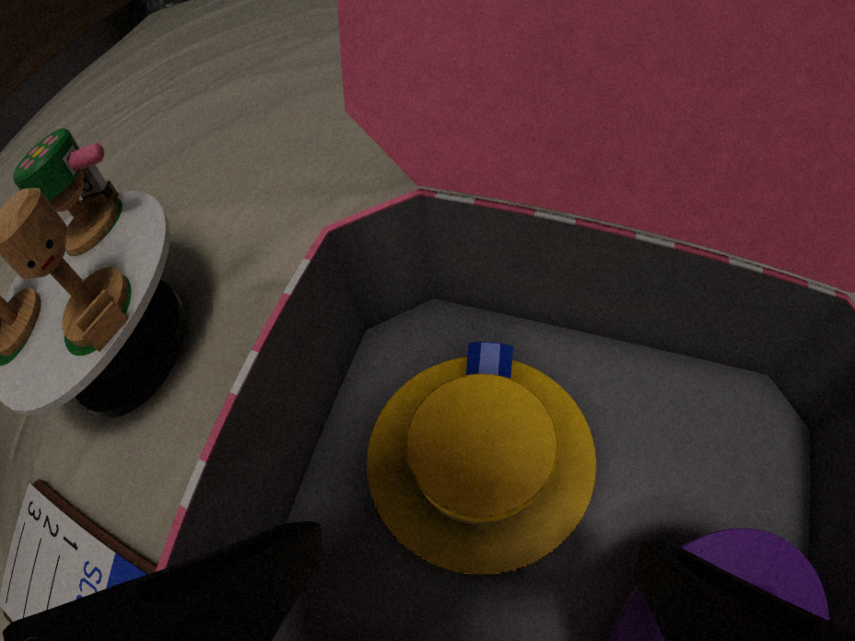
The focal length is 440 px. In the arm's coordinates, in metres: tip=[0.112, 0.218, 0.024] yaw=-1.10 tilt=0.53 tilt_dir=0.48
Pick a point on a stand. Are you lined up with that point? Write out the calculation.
Stand: pixel (29, 213)
Spot straight below the gripper: (479, 565)
Error right in the image ≈ -0.213 m
Error up in the image ≈ 0.094 m
Image right, in the arm's axes = (cos(yaw), sin(yaw)) = (cos(-1.10), sin(-1.10)) = (0.454, -0.891)
Image up, in the arm's axes = (-sin(yaw), cos(yaw)) = (0.891, 0.454)
Move = error right · image right + error up · image up = -0.213 · (0.454, -0.891) + 0.094 · (0.891, 0.454) = (-0.013, 0.232) m
New position = tip + move = (0.112, 0.218) + (-0.013, 0.232) = (0.099, 0.450) m
Length of the move = √((-0.013)² + 0.232²) = 0.232 m
Lined up (within 0.02 m)? 0.232 ≥ 0.02, so no
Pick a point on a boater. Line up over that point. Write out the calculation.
Boater: pixel (496, 423)
Spot straight below the gripper: (479, 565)
Error right in the image ≈ 0.003 m
Error up in the image ≈ 0.048 m
Image right, in the arm's axes = (cos(yaw), sin(yaw)) = (cos(-1.10), sin(-1.10)) = (0.454, -0.891)
Image up, in the arm's axes = (-sin(yaw), cos(yaw)) = (0.891, 0.454)
Move = error right · image right + error up · image up = 0.003 · (0.454, -0.891) + 0.048 · (0.891, 0.454) = (0.044, 0.019) m
New position = tip + move = (0.112, 0.218) + (0.044, 0.019) = (0.156, 0.237) m
Length of the move = √(0.044² + 0.019²) = 0.048 m
Lined up to begin with (within 0.02 m)? 0.048 ≥ 0.02, so no
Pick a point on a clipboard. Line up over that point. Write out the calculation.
Clipboard: pixel (64, 505)
Spot straight below the gripper: (479, 565)
Error right in the image ≈ -0.292 m
Error up in the image ≈ -0.025 m, ignoring height (the point only appears above the landing spot because of the viewpoint)
Image right, in the arm's axes = (cos(yaw), sin(yaw)) = (cos(-1.10), sin(-1.10)) = (0.454, -0.891)
Image up, in the arm's axes = (-sin(yaw), cos(yaw)) = (0.891, 0.454)
Move = error right · image right + error up · image up = -0.292 · (0.454, -0.891) + (-0.025) · (0.891, 0.454) = (-0.155, 0.249) m
New position = tip + move = (0.112, 0.218) + (-0.155, 0.249) = (-0.043, 0.467) m
Length of the move = √((-0.155)² + 0.249²) = 0.293 m
Lined up to begin with (within 0.02 m)? 0.293 ≥ 0.02, so no
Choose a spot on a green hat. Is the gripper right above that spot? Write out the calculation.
Green hat: pixel (45, 168)
Spot straight below the gripper: (479, 565)
Error right in the image ≈ -0.271 m
Error up in the image ≈ 0.148 m
Image right, in the arm's axes = (cos(yaw), sin(yaw)) = (cos(-1.10), sin(-1.10)) = (0.454, -0.891)
Image up, in the arm's axes = (-sin(yaw), cos(yaw)) = (0.891, 0.454)
Move = error right · image right + error up · image up = -0.271 · (0.454, -0.891) + 0.148 · (0.891, 0.454) = (0.009, 0.309) m
New position = tip + move = (0.112, 0.218) + (0.009, 0.309) = (0.121, 0.527) m
Length of the move = √(0.009² + 0.309²) = 0.309 m
Lined up (within 0.02 m)? 0.309 ≥ 0.02, so no
